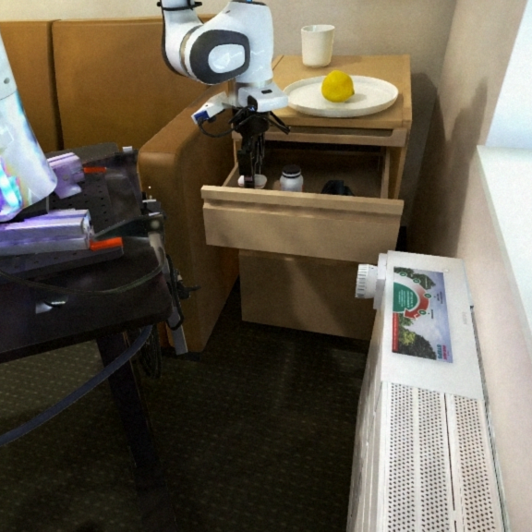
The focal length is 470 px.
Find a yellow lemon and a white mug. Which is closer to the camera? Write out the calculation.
Yellow lemon: pixel (340, 90), depth: about 105.1 cm
White mug: pixel (316, 47), depth: about 130.4 cm
Depths: 105.1 < 130.4
Closer: yellow lemon
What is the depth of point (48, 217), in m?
0.638
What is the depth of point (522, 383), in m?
0.478
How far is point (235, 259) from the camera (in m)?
1.619
